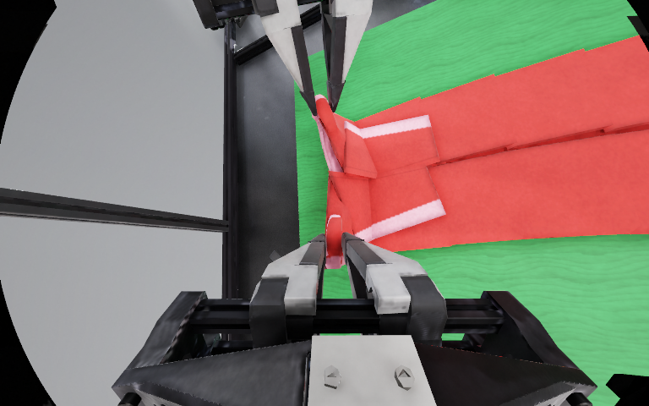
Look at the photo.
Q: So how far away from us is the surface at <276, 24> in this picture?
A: 5.1 in
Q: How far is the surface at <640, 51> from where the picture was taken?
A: 6.6 in
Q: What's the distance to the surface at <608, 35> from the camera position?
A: 7.3 in
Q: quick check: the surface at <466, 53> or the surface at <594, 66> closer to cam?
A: the surface at <594, 66>
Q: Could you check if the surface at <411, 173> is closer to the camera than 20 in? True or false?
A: true
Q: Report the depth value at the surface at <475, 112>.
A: 8.1 in
